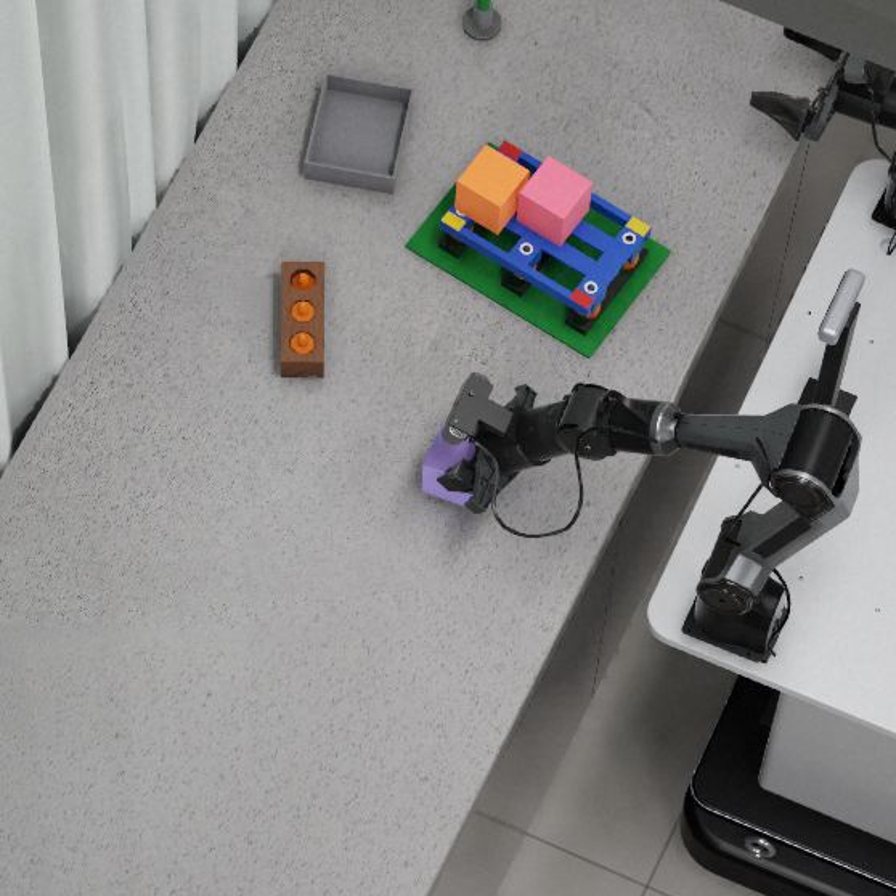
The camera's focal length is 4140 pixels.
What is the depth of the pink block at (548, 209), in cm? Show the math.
Real span ≈ 8.1 cm
Opposite edges: (536, 231), (572, 170)
Apparent span = √((572 - 536)² + (231 - 170)²) = 71 px
Depth = focal length × real span / apparent span = 4140 × 8.1 / 71 = 472.3 cm
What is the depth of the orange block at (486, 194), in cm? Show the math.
Real span ≈ 8.1 cm
Opposite edges: (472, 219), (508, 159)
Apparent span = √((508 - 472)² + (219 - 159)²) = 70 px
Depth = focal length × real span / apparent span = 4140 × 8.1 / 70 = 479.1 cm
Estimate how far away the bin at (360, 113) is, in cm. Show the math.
Real span ≈ 10.9 cm
Opposite edges: (313, 123), (404, 143)
Apparent span = √((404 - 313)² + (143 - 123)²) = 93 px
Depth = focal length × real span / apparent span = 4140 × 10.9 / 93 = 485.2 cm
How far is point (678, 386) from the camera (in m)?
4.61
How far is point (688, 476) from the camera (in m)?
5.25
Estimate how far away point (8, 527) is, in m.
4.49
